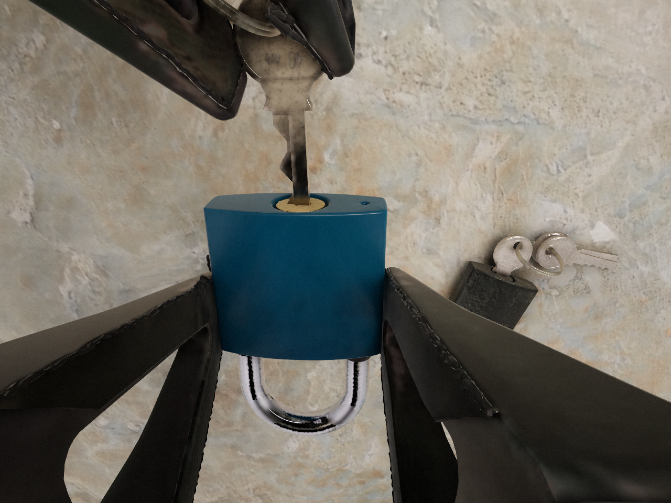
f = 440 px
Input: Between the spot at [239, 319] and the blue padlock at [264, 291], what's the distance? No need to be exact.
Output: roughly 0.01 m
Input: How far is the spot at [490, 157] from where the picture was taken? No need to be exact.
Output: 0.18 m or so.
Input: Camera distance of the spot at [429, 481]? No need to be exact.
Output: Roughly 0.08 m.
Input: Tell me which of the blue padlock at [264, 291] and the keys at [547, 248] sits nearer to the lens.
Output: The blue padlock sits closer.
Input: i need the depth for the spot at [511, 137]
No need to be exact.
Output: Estimated at 0.18 m.
